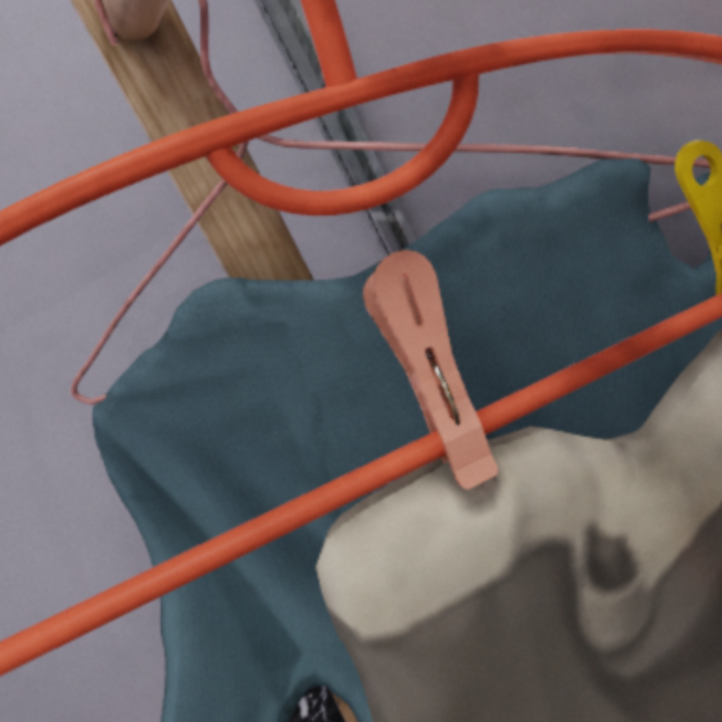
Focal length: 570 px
Prompt: the pink clothes peg near x=388, y=293 vs the grey garment near x=583, y=594, which is further away
Answer in a sentence.
Response: The grey garment, it's more distant.

Prompt: Estimate the camera's range to point x=702, y=596. Tell me briefly.
Response: 8.3 inches.

Prompt: Compute the depth of point x=89, y=276 in camera coordinates. Tell me briefly.
Response: Roughly 20.8 inches from the viewpoint.

Prompt: What's the depth of point x=216, y=273 in this frame? Answer in a sentence.
Response: I'd say 22.8 inches.

Prompt: Check whether the distance from the camera to point x=29, y=271 is below 10 inches. True or false?
Response: False.

